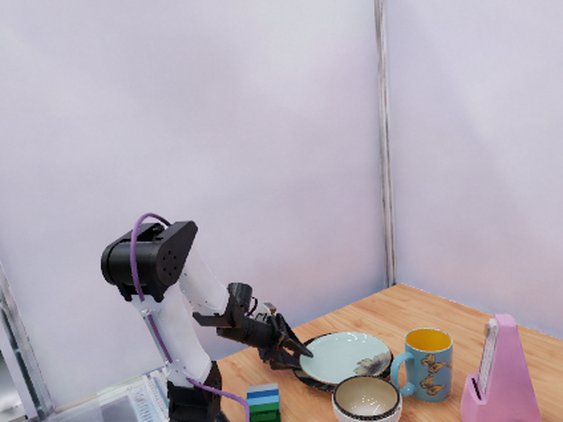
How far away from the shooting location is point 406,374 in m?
0.730

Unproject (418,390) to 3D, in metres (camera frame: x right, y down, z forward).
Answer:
(0.257, 0.341, 0.708)

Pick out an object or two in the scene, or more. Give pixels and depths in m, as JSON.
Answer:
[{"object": "pink metronome", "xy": [505, 380], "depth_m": 0.596}, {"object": "blue mug", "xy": [433, 354], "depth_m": 0.680}]

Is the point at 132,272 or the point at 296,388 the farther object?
the point at 296,388

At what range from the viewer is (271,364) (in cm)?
81.1

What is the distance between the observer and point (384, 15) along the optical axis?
44.17 inches

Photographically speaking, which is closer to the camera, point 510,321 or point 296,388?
point 510,321

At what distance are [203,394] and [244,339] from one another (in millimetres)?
196

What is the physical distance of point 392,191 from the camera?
4.009 ft

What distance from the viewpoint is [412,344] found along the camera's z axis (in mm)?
761

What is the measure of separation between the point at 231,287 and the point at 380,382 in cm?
35.5

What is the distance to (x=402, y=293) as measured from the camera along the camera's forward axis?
1.169 metres

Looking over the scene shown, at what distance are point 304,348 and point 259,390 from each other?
0.451ft

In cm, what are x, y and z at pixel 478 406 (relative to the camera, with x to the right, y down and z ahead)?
(31.8, 32.0, 61.0)

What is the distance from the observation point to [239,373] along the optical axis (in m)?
0.872

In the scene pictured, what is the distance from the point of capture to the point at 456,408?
691 millimetres

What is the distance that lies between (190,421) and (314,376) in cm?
27.0
